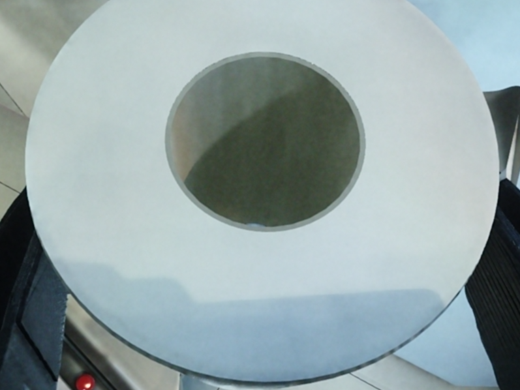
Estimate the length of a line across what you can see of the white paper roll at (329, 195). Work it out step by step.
Real size ≈ 8.6 cm
Endpoints: (27, 195), (497, 195)
Size in pixels = 497 - 27 = 470 px
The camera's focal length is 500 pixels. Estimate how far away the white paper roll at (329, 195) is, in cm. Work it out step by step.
Distance = focal length * real size / size in pixels = 500 * 8.6 / 470 = 9.1 cm
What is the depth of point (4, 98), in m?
1.126
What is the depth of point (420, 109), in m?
0.097
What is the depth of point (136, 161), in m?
0.091
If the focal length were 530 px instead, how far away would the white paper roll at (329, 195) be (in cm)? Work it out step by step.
Distance = focal length * real size / size in pixels = 530 * 8.6 / 470 = 9.7 cm
